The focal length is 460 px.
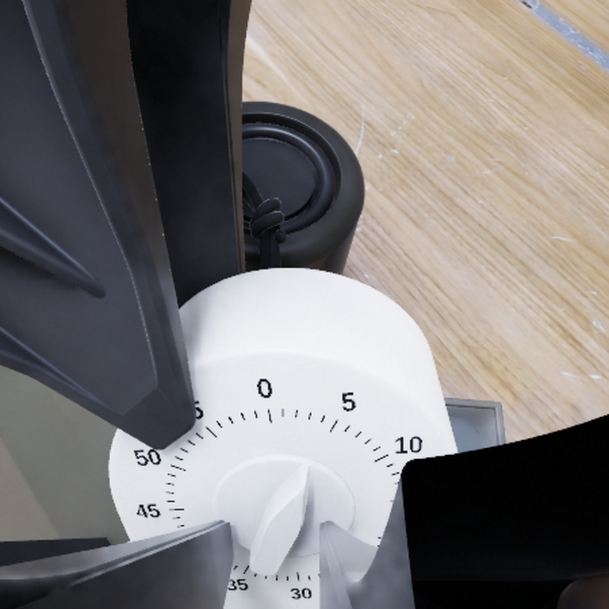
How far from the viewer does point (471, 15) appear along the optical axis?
0.41 metres

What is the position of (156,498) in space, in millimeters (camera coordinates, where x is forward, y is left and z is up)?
(105, 34, -44)

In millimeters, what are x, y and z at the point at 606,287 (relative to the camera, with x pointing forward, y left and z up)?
(294, -197, 10)

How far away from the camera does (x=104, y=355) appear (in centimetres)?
8.4

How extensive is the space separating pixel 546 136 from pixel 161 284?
0.36m

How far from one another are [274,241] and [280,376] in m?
0.06

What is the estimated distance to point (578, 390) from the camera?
0.854ft

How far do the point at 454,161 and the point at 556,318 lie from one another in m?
0.13

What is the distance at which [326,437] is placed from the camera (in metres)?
0.10

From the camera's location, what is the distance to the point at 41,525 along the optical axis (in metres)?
0.96

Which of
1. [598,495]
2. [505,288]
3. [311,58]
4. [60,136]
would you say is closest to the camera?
[598,495]

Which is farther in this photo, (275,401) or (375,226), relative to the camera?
(375,226)

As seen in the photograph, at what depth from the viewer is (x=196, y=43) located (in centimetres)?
9.9

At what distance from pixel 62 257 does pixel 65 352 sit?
0.02 meters

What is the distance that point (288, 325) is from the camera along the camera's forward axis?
0.305 ft

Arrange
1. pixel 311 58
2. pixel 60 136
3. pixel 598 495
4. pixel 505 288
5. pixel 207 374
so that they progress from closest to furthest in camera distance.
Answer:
pixel 598 495 < pixel 60 136 < pixel 207 374 < pixel 505 288 < pixel 311 58

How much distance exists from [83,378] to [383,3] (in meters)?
0.43

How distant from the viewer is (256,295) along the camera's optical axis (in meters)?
0.10

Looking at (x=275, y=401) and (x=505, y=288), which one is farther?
(x=505, y=288)

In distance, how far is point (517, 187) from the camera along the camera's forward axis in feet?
1.07

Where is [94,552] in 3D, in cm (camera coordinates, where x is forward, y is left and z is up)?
(5.8, 2.7, -3.1)

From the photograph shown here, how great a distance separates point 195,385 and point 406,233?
0.23m

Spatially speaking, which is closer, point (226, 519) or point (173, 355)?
point (173, 355)
